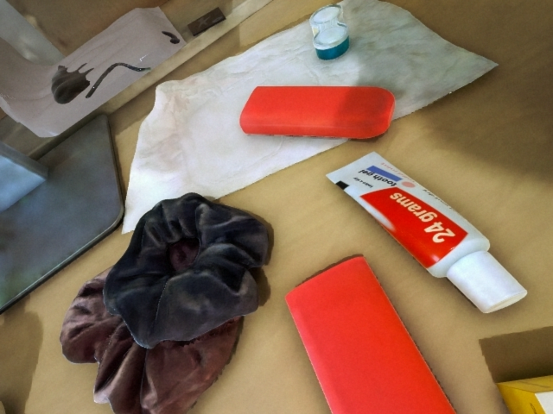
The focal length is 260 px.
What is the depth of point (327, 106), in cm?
17.1
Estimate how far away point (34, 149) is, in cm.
33.4
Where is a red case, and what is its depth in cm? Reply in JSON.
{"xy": [353, 116], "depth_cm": 16.0}
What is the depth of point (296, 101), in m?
0.183
